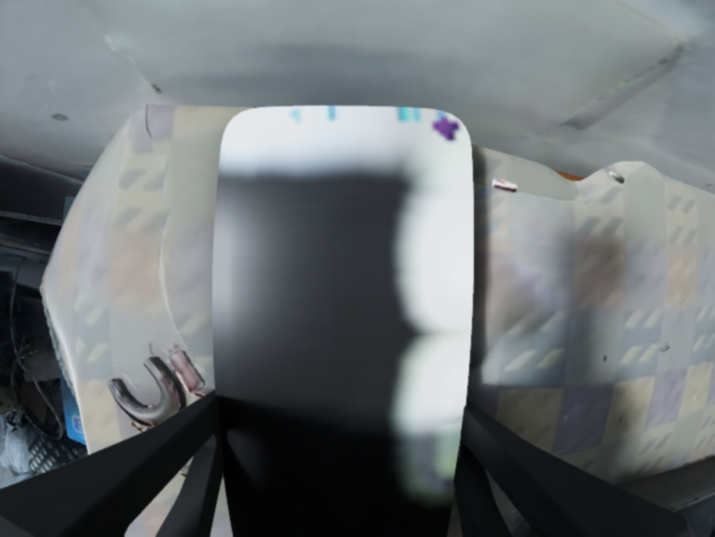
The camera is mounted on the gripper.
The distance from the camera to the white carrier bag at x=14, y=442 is thirty-six centimetres.
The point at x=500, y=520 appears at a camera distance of seven centimetres.
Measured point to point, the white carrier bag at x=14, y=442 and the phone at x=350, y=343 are sixty-nine centimetres apart.
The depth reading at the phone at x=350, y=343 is nine centimetres.
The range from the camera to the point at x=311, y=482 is nine centimetres.
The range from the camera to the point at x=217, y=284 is nine centimetres.
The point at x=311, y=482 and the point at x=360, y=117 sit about ten centimetres from each other.
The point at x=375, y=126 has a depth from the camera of nine centimetres.
